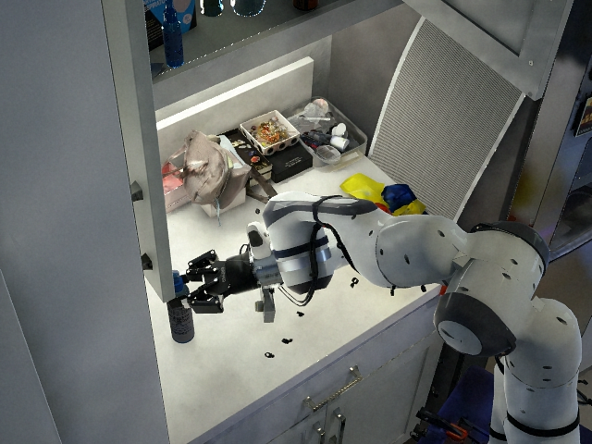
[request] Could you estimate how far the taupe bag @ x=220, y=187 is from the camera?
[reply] 1.85 m.
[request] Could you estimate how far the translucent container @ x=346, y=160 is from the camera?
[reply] 2.07 m.
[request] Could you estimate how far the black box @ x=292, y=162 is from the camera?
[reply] 2.04 m.
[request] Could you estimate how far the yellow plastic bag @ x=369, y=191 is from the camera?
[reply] 1.97 m.
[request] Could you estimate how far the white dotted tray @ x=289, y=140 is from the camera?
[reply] 2.05 m.
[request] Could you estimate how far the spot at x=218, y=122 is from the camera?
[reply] 2.04 m.
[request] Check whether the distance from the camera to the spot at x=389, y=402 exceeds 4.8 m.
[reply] No.
